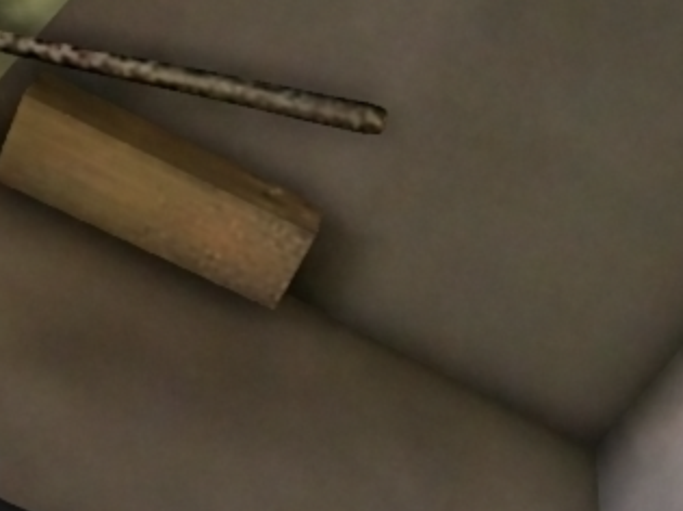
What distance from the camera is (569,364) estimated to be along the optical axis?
0.332m

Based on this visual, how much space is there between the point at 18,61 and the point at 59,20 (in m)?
0.016

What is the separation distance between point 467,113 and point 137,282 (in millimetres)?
90

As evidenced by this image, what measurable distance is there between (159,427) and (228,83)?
8.2cm

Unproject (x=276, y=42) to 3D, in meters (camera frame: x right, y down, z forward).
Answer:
(-0.015, -0.051, 0.297)

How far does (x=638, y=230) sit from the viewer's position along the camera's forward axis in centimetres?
30.9

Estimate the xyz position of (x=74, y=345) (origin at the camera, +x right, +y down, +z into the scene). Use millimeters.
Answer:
(-60, 20, 288)

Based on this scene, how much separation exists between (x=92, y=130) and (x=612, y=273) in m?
0.133

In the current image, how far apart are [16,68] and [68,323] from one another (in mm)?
66

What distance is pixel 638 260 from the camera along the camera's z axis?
31.3cm

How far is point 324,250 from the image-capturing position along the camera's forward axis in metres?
0.324

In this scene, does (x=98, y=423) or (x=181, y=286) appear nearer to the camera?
(x=98, y=423)

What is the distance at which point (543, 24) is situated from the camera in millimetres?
286

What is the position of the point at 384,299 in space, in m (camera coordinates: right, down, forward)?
(0.012, 0.012, 0.329)

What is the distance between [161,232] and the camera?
31.0cm

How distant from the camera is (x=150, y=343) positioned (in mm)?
298

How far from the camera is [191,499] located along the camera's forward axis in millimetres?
273

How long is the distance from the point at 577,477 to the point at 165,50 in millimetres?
154

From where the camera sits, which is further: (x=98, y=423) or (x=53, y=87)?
(x=53, y=87)

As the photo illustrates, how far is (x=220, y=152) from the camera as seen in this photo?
314 millimetres
